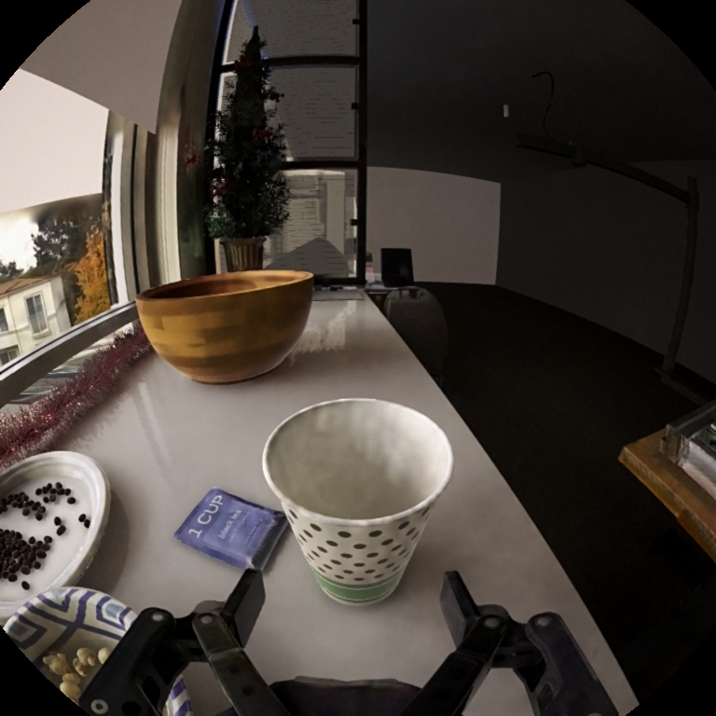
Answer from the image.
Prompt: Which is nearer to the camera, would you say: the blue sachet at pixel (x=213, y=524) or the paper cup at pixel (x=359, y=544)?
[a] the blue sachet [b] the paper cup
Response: [b] the paper cup

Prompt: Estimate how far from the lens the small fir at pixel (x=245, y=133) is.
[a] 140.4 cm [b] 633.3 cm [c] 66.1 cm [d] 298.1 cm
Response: [c] 66.1 cm

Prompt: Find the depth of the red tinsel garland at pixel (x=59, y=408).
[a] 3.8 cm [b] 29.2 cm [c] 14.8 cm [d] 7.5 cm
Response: [b] 29.2 cm

